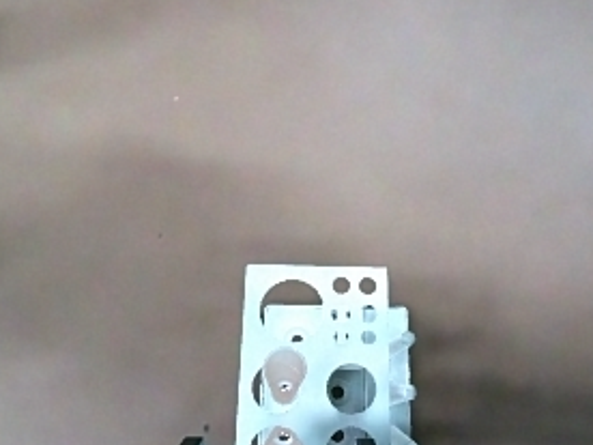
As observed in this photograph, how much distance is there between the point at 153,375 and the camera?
0.285 m

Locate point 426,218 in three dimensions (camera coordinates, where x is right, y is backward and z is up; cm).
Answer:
(10.0, -32.5, -0.2)

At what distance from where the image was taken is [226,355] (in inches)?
11.37

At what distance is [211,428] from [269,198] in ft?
0.563

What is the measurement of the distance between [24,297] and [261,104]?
0.229 meters

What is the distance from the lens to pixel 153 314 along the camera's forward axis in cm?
30.3

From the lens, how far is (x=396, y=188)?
1.103 feet

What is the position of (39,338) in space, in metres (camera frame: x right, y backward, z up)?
(-0.178, -0.299, -0.086)

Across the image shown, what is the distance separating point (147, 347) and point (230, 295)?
68mm

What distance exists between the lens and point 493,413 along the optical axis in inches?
10.45

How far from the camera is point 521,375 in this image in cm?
27.5

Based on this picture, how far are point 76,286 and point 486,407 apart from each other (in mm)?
302

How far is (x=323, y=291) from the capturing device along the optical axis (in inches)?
8.17

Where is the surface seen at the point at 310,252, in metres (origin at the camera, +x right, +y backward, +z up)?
(0.012, -0.318, -0.027)

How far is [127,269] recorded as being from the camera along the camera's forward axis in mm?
317

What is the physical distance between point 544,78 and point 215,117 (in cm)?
27.2

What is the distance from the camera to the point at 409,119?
1.182 ft
